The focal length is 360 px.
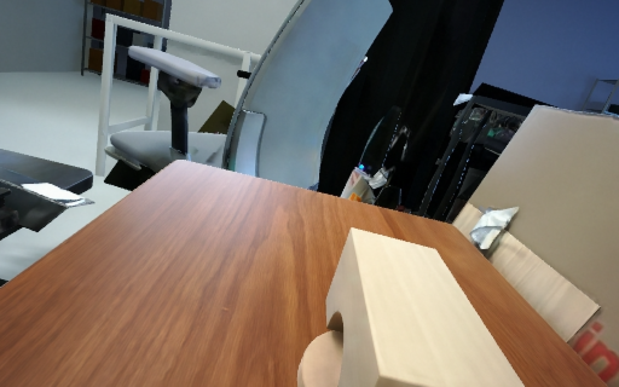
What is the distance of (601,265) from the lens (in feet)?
0.90

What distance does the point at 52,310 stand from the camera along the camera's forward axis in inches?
6.54

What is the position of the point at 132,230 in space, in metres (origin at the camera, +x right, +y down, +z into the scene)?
(-0.120, 0.025, 0.246)

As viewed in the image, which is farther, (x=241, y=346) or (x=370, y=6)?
(x=370, y=6)

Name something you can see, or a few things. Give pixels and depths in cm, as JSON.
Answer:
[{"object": "crumpled silvery wrapper", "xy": [495, 223], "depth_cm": 39.5}]

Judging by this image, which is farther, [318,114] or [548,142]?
[318,114]

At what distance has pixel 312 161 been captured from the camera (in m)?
1.04

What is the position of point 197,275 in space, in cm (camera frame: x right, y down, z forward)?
(-6.7, 4.9, 21.9)

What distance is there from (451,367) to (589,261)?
294 mm

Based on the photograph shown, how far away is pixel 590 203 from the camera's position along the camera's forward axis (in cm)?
30.8

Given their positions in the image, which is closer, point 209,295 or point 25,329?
point 25,329

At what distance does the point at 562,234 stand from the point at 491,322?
12.8 centimetres

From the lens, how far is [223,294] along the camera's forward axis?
20.8cm

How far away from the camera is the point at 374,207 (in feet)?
1.41

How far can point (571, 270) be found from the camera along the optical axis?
0.973 feet

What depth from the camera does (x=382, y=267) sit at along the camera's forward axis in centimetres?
9.6

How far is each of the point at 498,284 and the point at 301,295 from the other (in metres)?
0.19

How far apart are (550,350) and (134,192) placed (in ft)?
1.07
